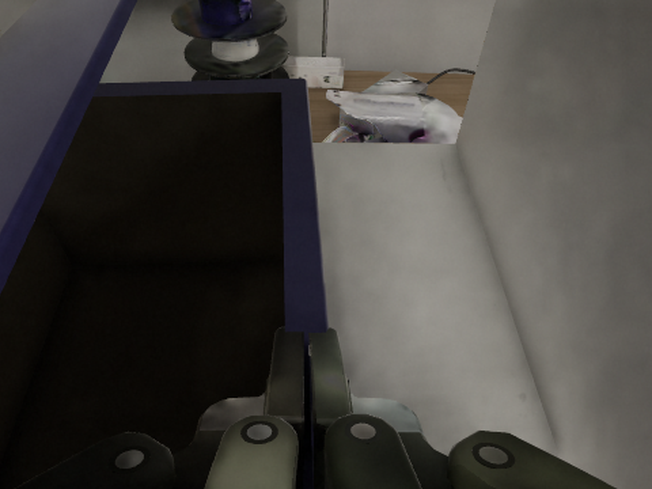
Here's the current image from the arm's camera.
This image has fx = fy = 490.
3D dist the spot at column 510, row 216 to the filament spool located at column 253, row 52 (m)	0.791
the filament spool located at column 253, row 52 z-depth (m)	0.926
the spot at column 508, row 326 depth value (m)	0.245
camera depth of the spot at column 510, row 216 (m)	0.254
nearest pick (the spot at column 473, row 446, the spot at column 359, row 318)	spot at column 473, row 446
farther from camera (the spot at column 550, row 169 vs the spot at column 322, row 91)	spot at column 322, row 91
